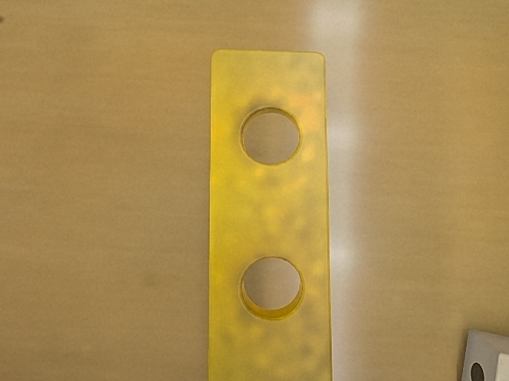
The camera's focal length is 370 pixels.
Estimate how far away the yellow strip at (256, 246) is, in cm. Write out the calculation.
Actual size ≈ 2.3 cm
Endpoints: (209, 246), (329, 246)
Size in the image = 329 − 209 = 120 px
Depth = focal length × actual size ÷ size in the image = 370 × 2.3 ÷ 120 = 7.1 cm
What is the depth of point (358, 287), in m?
0.18
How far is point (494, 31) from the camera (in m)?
0.18
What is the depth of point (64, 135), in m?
0.18
